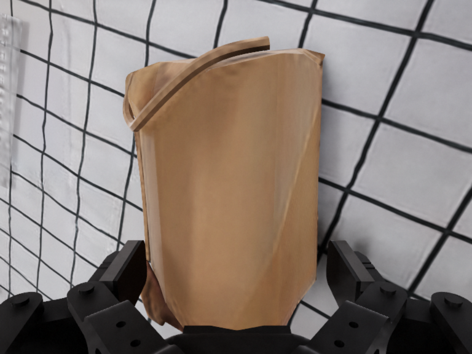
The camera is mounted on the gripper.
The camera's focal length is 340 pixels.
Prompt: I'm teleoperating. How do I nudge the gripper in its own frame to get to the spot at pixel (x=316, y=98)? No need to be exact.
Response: Go 4 cm right, 7 cm up and 2 cm forward.

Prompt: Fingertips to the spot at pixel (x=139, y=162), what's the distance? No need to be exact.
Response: Something like 7 cm.

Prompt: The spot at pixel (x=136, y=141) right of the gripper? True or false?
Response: False

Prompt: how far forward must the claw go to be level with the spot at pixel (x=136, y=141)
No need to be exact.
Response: It's 3 cm.

